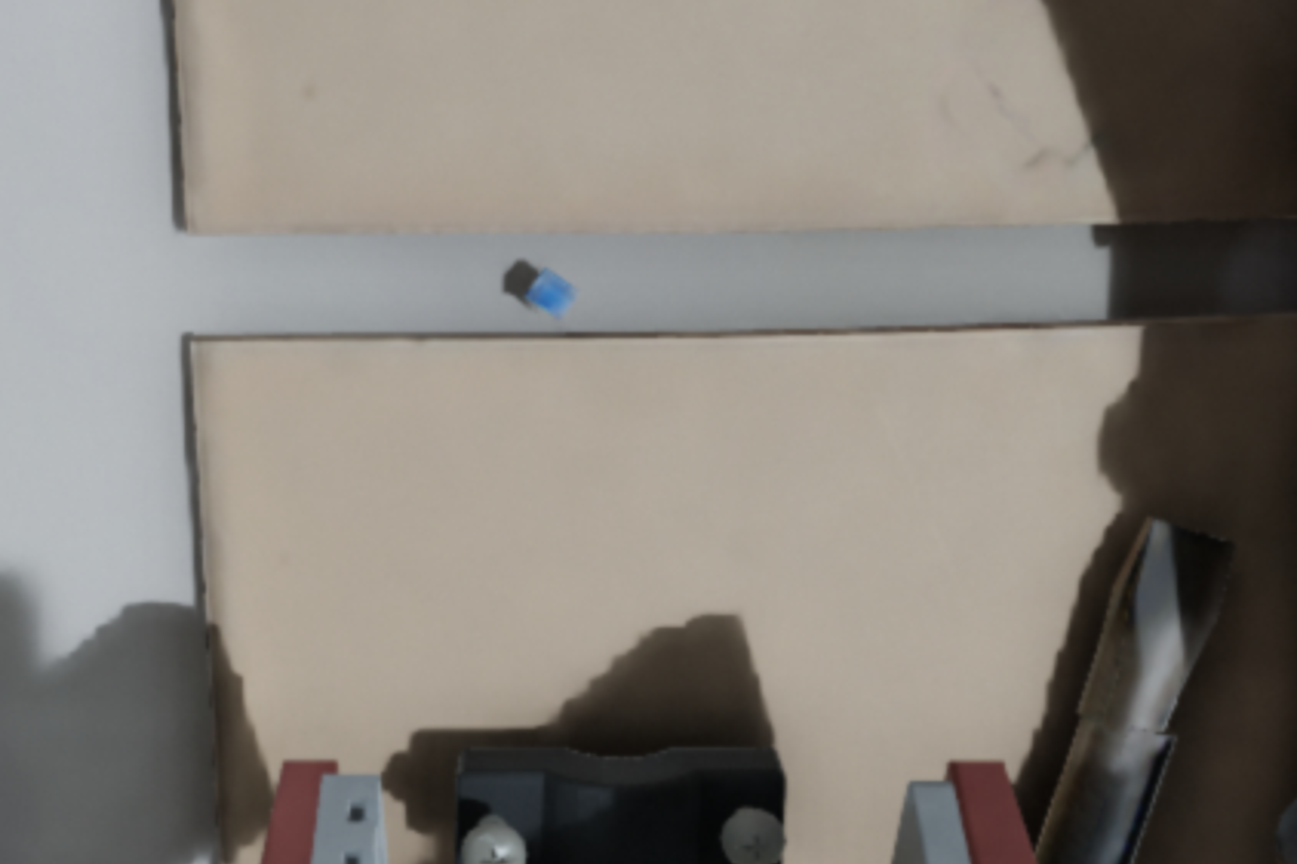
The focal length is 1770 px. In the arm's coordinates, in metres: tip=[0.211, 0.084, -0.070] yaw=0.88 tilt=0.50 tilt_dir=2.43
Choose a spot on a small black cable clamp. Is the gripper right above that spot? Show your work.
Small black cable clamp: pixel (579, 807)
Where the gripper would land: (621, 721)
Offset right in the image ~ -0.004 m
Offset up in the image ~ -0.002 m
Image right, in the arm's axes = (cos(yaw), sin(yaw)) = (cos(0.88), sin(0.88)) = (0.637, 0.771)
Image up, in the arm's axes = (-sin(yaw), cos(yaw)) = (-0.771, 0.637)
Move = offset right * image right + offset up * image up = -0.004 * (0.637, 0.771) + (-0.002) * (-0.771, 0.637) = (-0.001, -0.004) m
Goal = tip + move = (0.211, 0.084) + (-0.001, -0.004) = (0.210, 0.080) m
Length of the move = sqrt((-0.001)**2 + (-0.004)**2) = 0.004 m
Lined up (within 0.02 m)? 0.004 < 0.02, so yes
